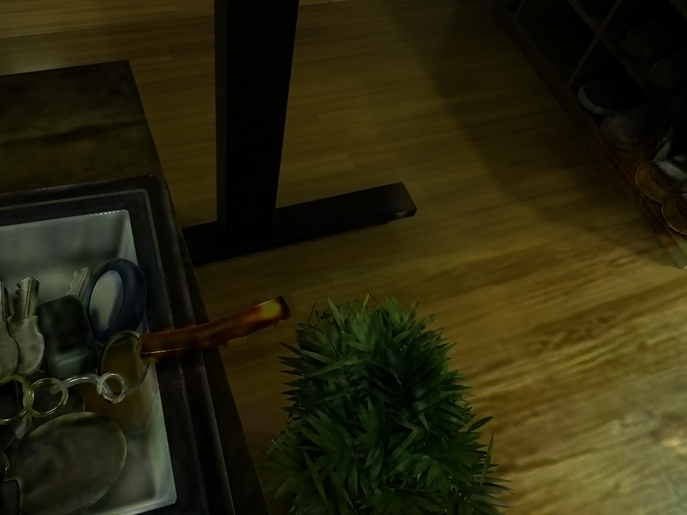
What's the distance to the small palm seen at 345,393 from the camera position? A rough figure will do. -> About 66 cm
Guess how far pixel 521,392 is from the lens. A rough figure will do. -> About 113 cm
How far does pixel 452,295 lie from the point of view of this shot? A rough figure will do. -> About 122 cm
Depth-wise, which is further back, pixel 437,498 or pixel 396,43? -> Pixel 396,43
Find the depth of pixel 263,256. A rough figure will do. -> About 120 cm
Compute the depth of pixel 309,183 in camera coordinates. A rough figure will do. -> About 131 cm
Is it more than 100 cm from the camera to pixel 633,131? (Y/N) -> Y
